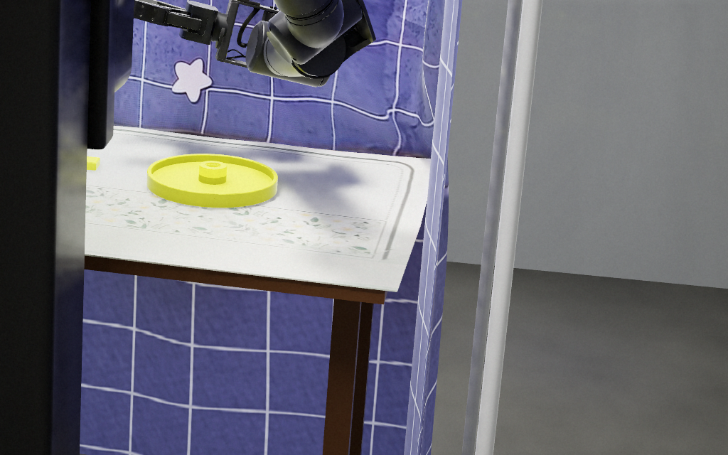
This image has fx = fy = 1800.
Tell me how much more distant pixel (598, 14) is than the yellow round plate at pixel (220, 182).
a) 1.09 m
b) 1.71 m
Answer:
b)
What's the range from the camera to pixel (28, 454)?
a) 1.38 m
b) 2.12 m
c) 3.24 m
Answer:
b)
depth from camera for pixel (237, 310)
a) 1.43 m
b) 0.68 m
c) 3.02 m
d) 0.32 m
Answer:
c)
